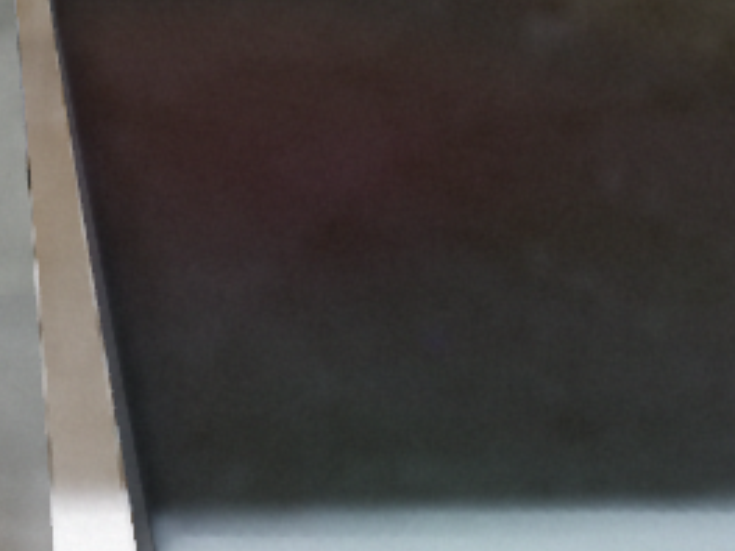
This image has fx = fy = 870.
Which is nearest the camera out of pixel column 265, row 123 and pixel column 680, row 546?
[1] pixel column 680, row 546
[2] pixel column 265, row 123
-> [1] pixel column 680, row 546
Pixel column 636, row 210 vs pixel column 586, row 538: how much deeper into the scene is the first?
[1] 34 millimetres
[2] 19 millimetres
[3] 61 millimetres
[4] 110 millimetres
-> [4] 110 millimetres
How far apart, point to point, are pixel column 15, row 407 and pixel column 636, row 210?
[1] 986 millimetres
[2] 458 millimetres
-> [2] 458 millimetres
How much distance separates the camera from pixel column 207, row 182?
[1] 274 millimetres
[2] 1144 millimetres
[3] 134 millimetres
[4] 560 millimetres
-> [1] 274 millimetres
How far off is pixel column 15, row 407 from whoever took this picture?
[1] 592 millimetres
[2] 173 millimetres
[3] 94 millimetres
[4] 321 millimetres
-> [1] 592 millimetres
